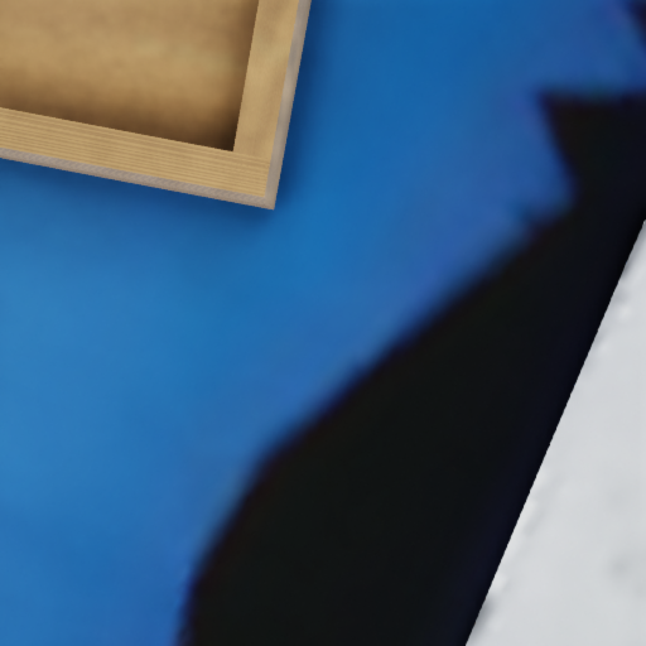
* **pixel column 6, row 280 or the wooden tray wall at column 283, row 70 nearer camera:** the wooden tray wall at column 283, row 70
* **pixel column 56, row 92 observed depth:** 14.0 cm
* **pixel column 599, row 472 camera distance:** 15.3 cm
